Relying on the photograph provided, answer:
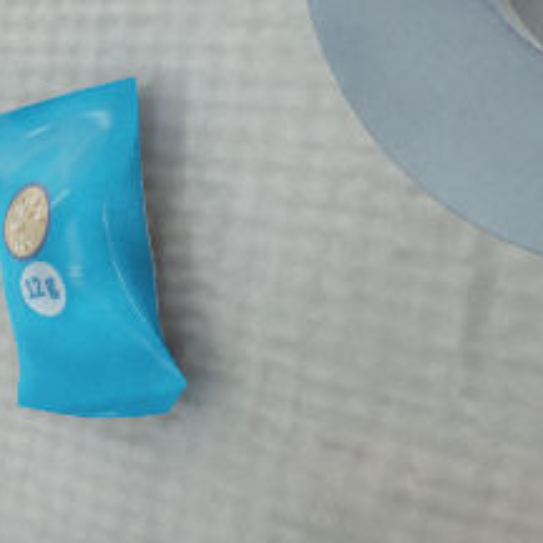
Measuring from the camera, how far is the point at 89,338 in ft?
0.939

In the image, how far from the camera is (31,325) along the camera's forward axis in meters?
0.297

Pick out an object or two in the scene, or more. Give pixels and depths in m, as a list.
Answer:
- blue snack packet [76,330]: 0.287 m

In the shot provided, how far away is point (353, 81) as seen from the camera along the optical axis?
0.067 m

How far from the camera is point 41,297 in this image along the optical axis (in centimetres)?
28.7

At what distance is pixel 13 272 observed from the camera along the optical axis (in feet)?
0.963

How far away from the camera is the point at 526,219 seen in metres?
0.060

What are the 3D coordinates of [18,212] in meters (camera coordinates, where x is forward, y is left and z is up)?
(0.293, 0.076, 0.018)

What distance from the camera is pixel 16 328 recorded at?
30.3cm

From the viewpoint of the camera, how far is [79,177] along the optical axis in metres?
0.282
